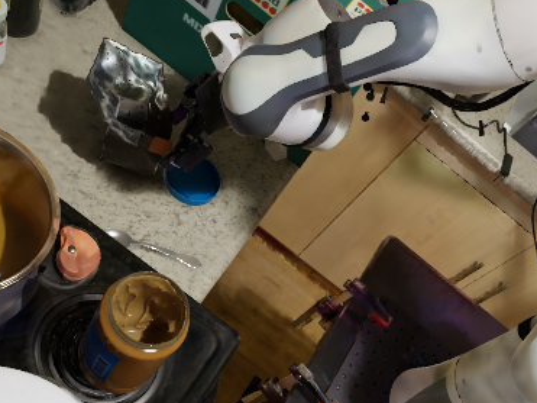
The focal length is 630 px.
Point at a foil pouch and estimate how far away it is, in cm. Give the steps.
Position in the image: (132, 102)
Opposite edges: (120, 43), (142, 175)
Size in the image = sqrt((142 - 120)^2 + (175 - 43)^2) = 134 px
True size ≈ 20.6 cm
Depth = focal length * true size / size in the image = 630 * 20.6 / 134 = 96.9 cm
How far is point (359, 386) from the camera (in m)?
1.028
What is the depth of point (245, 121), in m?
0.699
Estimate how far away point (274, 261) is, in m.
2.151
